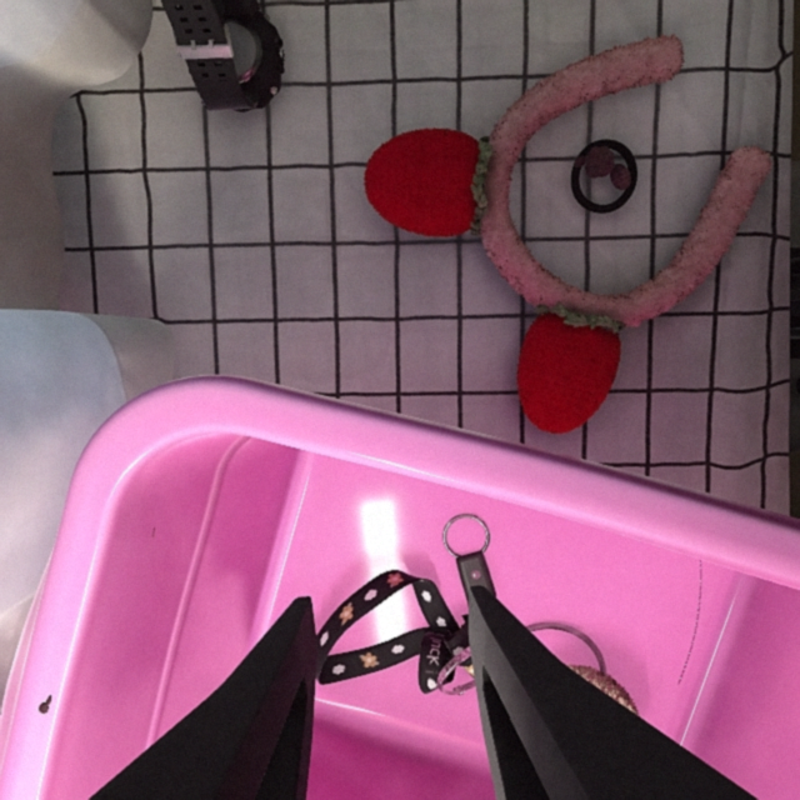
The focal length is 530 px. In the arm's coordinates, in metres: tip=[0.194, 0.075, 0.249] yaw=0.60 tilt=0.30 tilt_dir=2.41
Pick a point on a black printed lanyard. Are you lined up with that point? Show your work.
Black printed lanyard: at (435, 611)
Where the gripper would land: (411, 437)
Offset right in the image: about 0.010 m
Offset up in the image: about -0.115 m
Image right, in the arm's axes = (cos(yaw), sin(yaw)) = (cos(0.60), sin(0.60)) = (0.825, 0.565)
Image up, in the arm's axes = (-sin(yaw), cos(yaw)) = (-0.565, 0.825)
Move = offset right * image right + offset up * image up = 0.010 * (0.825, 0.565) + (-0.115) * (-0.565, 0.825) = (0.073, -0.089) m
New position = tip + move = (0.194, 0.075) + (0.073, -0.089) = (0.267, -0.014) m
Length of the move = sqrt(0.073^2 + (-0.089)^2) = 0.115 m
Lined up (within 0.02 m)? 0.115 >= 0.02, so no
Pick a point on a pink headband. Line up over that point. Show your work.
Pink headband: at (565, 371)
Where the gripper would land: (411, 437)
Offset right in the image: about 0.088 m
Offset up in the image: about 0.038 m
Image right, in the arm's axes = (cos(yaw), sin(yaw)) = (cos(0.60), sin(0.60)) = (0.825, 0.565)
Image up, in the arm's axes = (-sin(yaw), cos(yaw)) = (-0.565, 0.825)
Move = offset right * image right + offset up * image up = 0.088 * (0.825, 0.565) + 0.038 * (-0.565, 0.825) = (0.051, 0.081) m
New position = tip + move = (0.194, 0.075) + (0.051, 0.081) = (0.245, 0.156) m
Length of the move = sqrt(0.051^2 + 0.081^2) = 0.096 m
Lined up before moving (within 0.02 m)? 0.096 >= 0.02, so no
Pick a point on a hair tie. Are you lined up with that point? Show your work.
Hair tie: at (595, 163)
Where the gripper would land: (411, 437)
Offset right in the image: about 0.113 m
Offset up in the image: about 0.156 m
Image right, in the arm's axes = (cos(yaw), sin(yaw)) = (cos(0.60), sin(0.60)) = (0.825, 0.565)
Image up, in the arm's axes = (-sin(yaw), cos(yaw)) = (-0.565, 0.825)
Move = offset right * image right + offset up * image up = 0.113 * (0.825, 0.565) + 0.156 * (-0.565, 0.825) = (0.005, 0.193) m
New position = tip + move = (0.194, 0.075) + (0.005, 0.193) = (0.199, 0.268) m
Length of the move = sqrt(0.005^2 + 0.193^2) = 0.193 m
Lined up (within 0.02 m)? 0.193 >= 0.02, so no
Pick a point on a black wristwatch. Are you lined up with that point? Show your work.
Black wristwatch: at (211, 46)
Where the gripper would land: (411, 437)
Offset right in the image: about -0.088 m
Offset up in the image: about 0.210 m
Image right, in the arm's axes = (cos(yaw), sin(yaw)) = (cos(0.60), sin(0.60)) = (0.825, 0.565)
Image up, in the arm's axes = (-sin(yaw), cos(yaw)) = (-0.565, 0.825)
Move = offset right * image right + offset up * image up = -0.088 * (0.825, 0.565) + 0.210 * (-0.565, 0.825) = (-0.191, 0.124) m
New position = tip + move = (0.194, 0.075) + (-0.191, 0.124) = (0.003, 0.199) m
Length of the move = sqrt((-0.191)^2 + 0.124^2) = 0.228 m
Lined up (within 0.02 m)? 0.228 >= 0.02, so no
